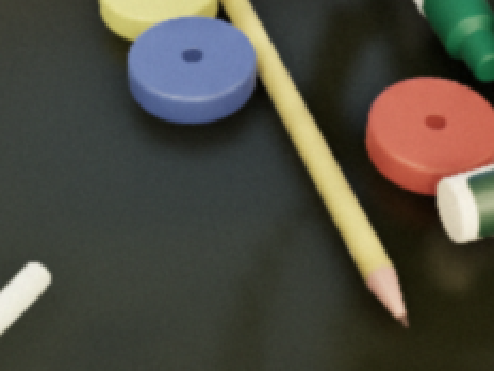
distance the red disc located at (416, 156) to the blue disc located at (186, 54): 7.5 cm
camera-nearest of the blue disc located at (186, 54) and the pencil: The pencil
the blue disc located at (186, 54) aperture needed: 3.6 cm
the red disc located at (416, 156) observed depth: 27.8 cm
